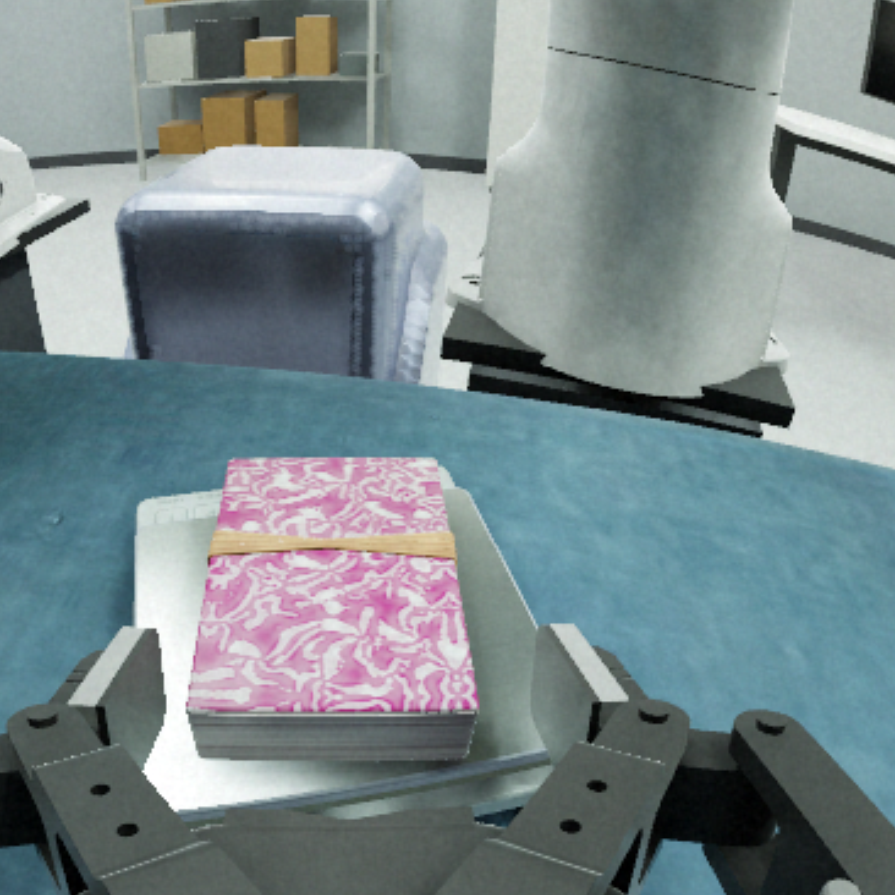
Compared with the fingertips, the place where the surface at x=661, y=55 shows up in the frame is higher.
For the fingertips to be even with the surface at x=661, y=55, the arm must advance 5.1 in.
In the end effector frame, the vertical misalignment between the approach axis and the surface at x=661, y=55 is 7.3 in up.
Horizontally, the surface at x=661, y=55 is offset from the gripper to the right.
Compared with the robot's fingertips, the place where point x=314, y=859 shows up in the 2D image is lower.
